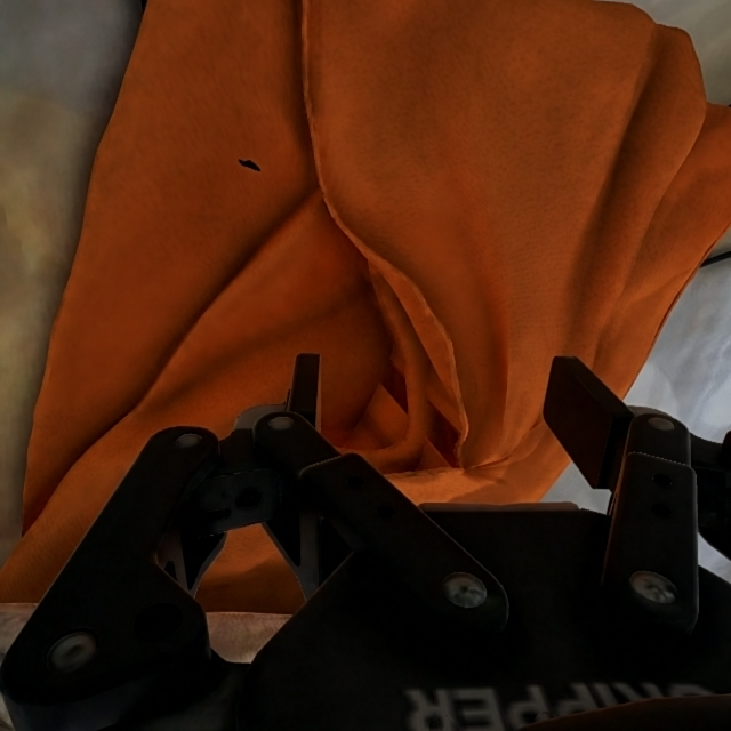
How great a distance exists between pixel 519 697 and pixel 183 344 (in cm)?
20.8

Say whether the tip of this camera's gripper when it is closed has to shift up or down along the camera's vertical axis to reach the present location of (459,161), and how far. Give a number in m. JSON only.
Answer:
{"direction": "up", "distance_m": 0.078}

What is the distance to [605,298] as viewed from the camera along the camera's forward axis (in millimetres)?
246

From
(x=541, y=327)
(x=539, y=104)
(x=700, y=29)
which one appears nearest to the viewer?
(x=539, y=104)

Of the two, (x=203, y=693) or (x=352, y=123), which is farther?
(x=352, y=123)

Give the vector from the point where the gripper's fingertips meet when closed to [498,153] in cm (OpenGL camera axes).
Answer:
(2.7, 7.9, -2.5)

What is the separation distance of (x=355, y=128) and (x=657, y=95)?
0.383ft

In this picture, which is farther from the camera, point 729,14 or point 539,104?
point 729,14

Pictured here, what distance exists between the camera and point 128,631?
7.0 centimetres

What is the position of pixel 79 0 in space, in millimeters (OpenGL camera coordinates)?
(-95, 122, -183)

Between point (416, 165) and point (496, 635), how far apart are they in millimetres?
178

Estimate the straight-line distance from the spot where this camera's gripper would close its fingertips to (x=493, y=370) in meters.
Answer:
0.053

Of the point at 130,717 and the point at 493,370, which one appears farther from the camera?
the point at 493,370

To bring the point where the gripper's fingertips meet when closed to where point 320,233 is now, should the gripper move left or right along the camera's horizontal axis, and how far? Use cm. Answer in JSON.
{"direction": "left", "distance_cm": 4.0}

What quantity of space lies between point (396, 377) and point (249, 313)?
0.072m

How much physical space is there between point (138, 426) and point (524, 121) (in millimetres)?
198

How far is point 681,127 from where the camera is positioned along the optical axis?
8.24 inches

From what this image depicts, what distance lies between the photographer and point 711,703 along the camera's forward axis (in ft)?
0.131

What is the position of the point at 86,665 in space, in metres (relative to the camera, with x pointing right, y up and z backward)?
(-0.034, -0.036, -0.066)

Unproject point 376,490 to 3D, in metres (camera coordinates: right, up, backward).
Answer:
(0.002, -0.021, -0.091)

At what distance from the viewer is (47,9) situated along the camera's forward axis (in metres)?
0.180

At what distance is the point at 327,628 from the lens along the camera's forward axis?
74mm

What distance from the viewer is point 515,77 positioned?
19.0 cm

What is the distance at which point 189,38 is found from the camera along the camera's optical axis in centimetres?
19.3

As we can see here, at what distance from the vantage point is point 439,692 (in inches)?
2.61

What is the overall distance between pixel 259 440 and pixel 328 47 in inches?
6.16

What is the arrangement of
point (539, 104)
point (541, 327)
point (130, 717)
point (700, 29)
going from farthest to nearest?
point (700, 29)
point (541, 327)
point (539, 104)
point (130, 717)
